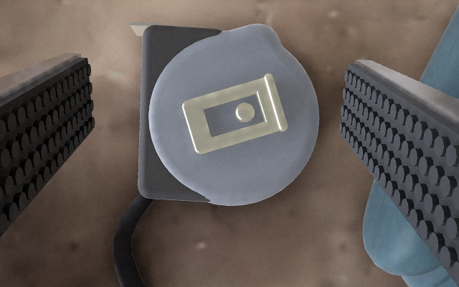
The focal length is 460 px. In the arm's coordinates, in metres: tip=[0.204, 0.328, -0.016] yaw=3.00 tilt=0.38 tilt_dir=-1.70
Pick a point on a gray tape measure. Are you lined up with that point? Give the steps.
Gray tape measure: pixel (253, 118)
Going straight down, the gripper lands at: (218, 96)
Error right in the picture ≈ 0.011 m
Error up in the picture ≈ -0.006 m
Picture right, in the arm's axes = (cos(yaw), sin(yaw)) = (cos(3.00), sin(3.00)) = (-0.990, 0.141)
Picture up, in the arm's axes = (-sin(yaw), cos(yaw)) = (-0.141, -0.990)
Move = error right · picture right + error up · picture up = 0.011 · (-0.990, 0.141) + (-0.006) · (-0.141, -0.990) = (-0.010, 0.007) m
New position = tip + move = (0.204, 0.328) + (-0.010, 0.007) = (0.194, 0.335) m
Length of the move = √((-0.010)² + 0.007²) = 0.012 m
Lined up (within 0.02 m)? 0.012 < 0.02, so yes
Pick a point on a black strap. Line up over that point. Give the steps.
Black strap: pixel (125, 257)
Going straight down, the gripper lands at: (218, 96)
Error right in the picture ≈ -0.031 m
Error up in the picture ≈ -0.054 m
Picture right, in the arm's axes = (cos(yaw), sin(yaw)) = (cos(3.00), sin(3.00)) = (-0.990, 0.141)
Picture up, in the arm's axes = (-sin(yaw), cos(yaw)) = (-0.141, -0.990)
Move = error right · picture right + error up · picture up = -0.031 · (-0.990, 0.141) + (-0.054) · (-0.141, -0.990) = (0.038, 0.049) m
New position = tip + move = (0.204, 0.328) + (0.038, 0.049) = (0.242, 0.377) m
Length of the move = √(0.038² + 0.049²) = 0.062 m
Lined up to begin with (within 0.02 m)? 0.062 ≥ 0.02, so no
